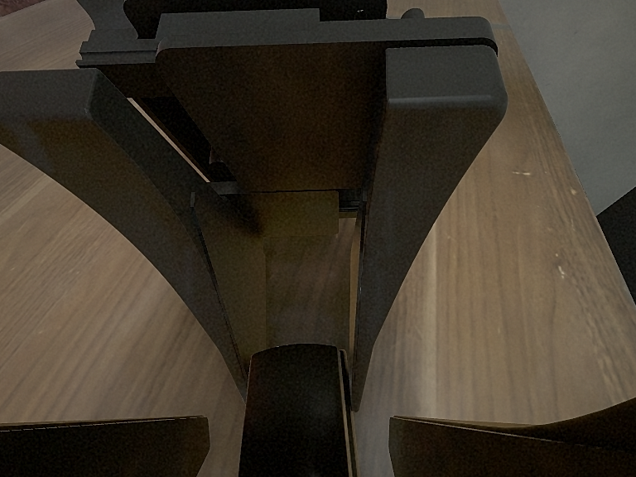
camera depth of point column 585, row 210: 17 cm
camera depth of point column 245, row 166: 8 cm
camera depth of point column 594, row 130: 60 cm
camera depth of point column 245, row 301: 10 cm
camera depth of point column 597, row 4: 44 cm
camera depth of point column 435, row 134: 4 cm
